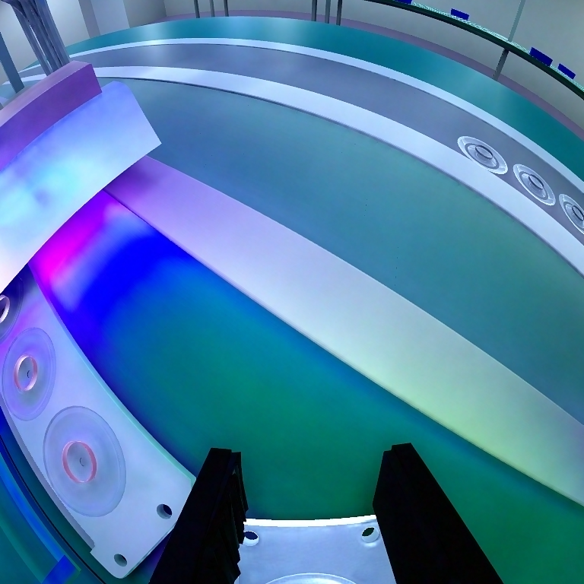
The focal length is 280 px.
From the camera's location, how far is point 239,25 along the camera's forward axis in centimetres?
44.7

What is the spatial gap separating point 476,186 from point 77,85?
28.7 cm

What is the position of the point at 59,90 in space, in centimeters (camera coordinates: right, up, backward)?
(-14.0, 12.2, -9.9)

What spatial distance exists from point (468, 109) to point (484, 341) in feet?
0.977

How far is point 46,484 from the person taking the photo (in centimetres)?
8.2

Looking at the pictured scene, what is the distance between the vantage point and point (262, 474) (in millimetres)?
99

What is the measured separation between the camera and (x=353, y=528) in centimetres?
8.2

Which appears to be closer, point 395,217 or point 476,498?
point 476,498

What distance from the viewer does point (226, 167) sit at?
18.1 cm

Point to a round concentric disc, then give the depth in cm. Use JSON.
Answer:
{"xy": [484, 154], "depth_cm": 20.2}

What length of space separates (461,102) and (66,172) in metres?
0.407

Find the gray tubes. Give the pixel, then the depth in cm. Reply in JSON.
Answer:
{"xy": [66, 61], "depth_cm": 21.5}

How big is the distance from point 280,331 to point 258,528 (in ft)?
0.285

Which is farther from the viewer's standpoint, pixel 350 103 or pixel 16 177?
pixel 350 103

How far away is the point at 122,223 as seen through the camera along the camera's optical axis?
0.518 ft

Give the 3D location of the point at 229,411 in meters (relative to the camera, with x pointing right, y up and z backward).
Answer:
(-0.027, -0.050, -0.111)

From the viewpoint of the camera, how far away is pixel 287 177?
175 millimetres

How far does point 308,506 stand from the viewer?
9.3 centimetres

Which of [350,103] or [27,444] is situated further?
[350,103]
